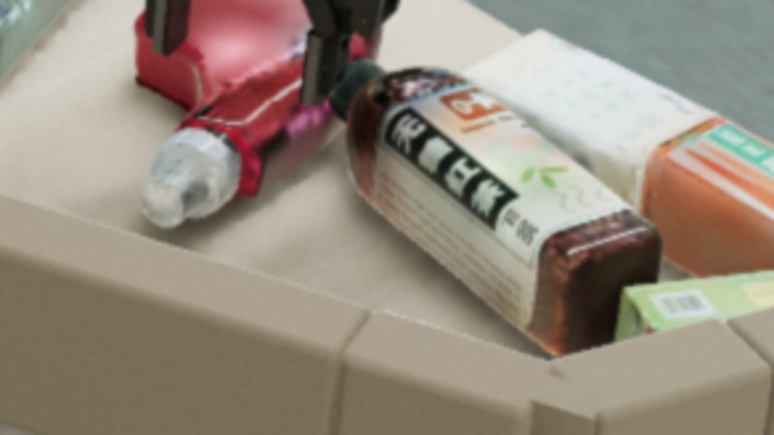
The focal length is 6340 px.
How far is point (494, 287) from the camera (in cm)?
272.9
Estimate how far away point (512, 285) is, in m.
2.72
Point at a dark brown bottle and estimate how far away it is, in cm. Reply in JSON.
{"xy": [544, 245], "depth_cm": 269.4}
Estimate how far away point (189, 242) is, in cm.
276.7
